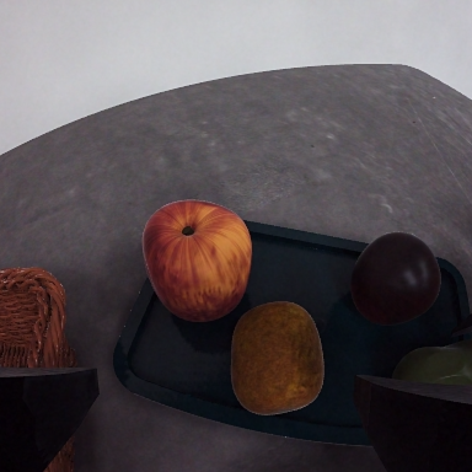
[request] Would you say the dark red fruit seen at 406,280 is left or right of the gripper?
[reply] Right
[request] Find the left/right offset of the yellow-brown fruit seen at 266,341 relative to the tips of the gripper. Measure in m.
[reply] 0.016 meters to the right
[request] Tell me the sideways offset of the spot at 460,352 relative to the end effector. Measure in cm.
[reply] 12.8 centimeters to the right
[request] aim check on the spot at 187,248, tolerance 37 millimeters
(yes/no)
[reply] No
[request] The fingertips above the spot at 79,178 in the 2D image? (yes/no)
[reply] No
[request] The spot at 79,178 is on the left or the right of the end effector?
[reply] Left
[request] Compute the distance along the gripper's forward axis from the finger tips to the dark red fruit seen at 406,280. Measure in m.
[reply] 0.066 meters
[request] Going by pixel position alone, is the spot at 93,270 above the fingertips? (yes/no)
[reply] Yes
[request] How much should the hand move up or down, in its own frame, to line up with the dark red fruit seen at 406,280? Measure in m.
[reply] 0.036 meters up
